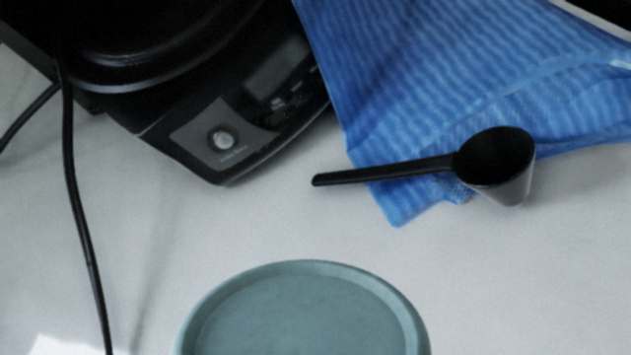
From the viewpoint of this shot, is the black coffee scoop at (x=511, y=160) under 200 millimeters away?
a. No b. Yes
Answer: a
Depth order question: does pixel (x=296, y=354) come after pixel (x=489, y=121) going away from the camera?
a. No b. Yes
Answer: a
Tell me the distance between the camera and the black power cord at (x=68, y=90).
a. 499 millimeters b. 1104 millimeters c. 335 millimeters d. 742 millimeters
Answer: c
